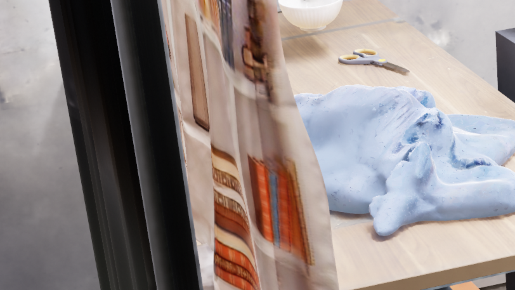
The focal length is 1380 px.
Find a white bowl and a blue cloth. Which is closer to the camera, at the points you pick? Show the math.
White bowl: pixel (316, 17), depth ~ 288.4 cm
Blue cloth: pixel (411, 150), depth ~ 220.2 cm
Compare the depths: 220.2 < 288.4
Closer: blue cloth
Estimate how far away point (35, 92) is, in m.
3.261
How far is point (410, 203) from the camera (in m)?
2.130
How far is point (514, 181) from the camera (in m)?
2.164
